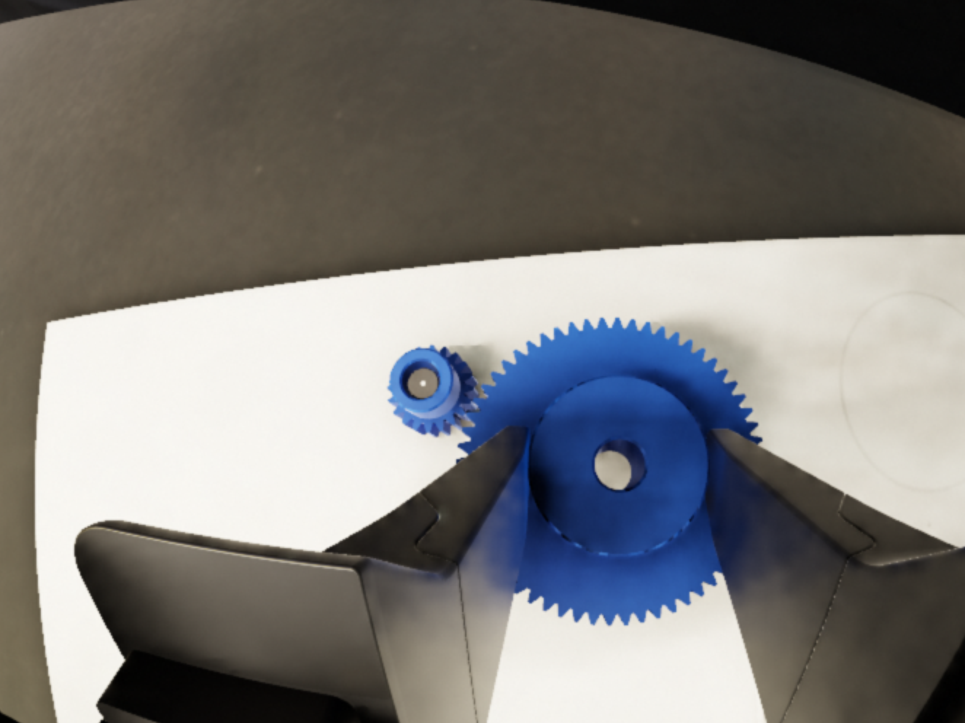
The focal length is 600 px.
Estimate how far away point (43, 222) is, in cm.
17.8
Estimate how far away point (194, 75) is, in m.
0.195
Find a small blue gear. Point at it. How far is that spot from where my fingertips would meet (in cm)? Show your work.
Where the fingertips would meet: pixel (611, 454), depth ≈ 11.2 cm
Small blue gear: pixel (456, 373), depth ≈ 14.7 cm
Forward = object depth - fingertip depth = 14.7 - 11.2 = 3.5 cm
Right of the fingertips ≈ -3.6 cm
Down from the fingertips ≈ -1.4 cm
Total distance = √(forward² + right² + down²) = √(3.5² + (-3.6)² + (-1.4)²) = 5.2 cm
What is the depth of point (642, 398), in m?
0.109
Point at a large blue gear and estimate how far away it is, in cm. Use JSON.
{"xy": [627, 410], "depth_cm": 10.8}
